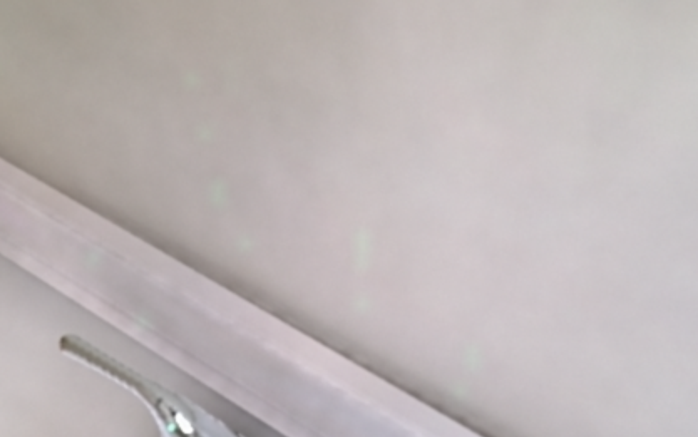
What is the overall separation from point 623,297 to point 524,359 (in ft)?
0.182

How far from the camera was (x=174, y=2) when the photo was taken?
24.8cm

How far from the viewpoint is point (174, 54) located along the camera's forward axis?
26.5 cm

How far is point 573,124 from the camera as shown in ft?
0.618

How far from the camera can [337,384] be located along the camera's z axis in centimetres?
31.7

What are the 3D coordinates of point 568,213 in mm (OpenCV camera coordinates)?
(61, 0, 206)

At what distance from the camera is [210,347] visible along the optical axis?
36.9 cm

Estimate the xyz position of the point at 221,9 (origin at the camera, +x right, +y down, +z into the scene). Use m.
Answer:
(-0.039, -0.061, 0.237)

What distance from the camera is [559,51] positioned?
0.586 ft

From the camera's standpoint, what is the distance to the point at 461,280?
0.824 ft

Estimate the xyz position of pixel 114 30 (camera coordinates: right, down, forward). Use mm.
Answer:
(-84, -64, 277)

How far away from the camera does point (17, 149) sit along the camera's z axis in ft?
1.301

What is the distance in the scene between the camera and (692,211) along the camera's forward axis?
183 millimetres
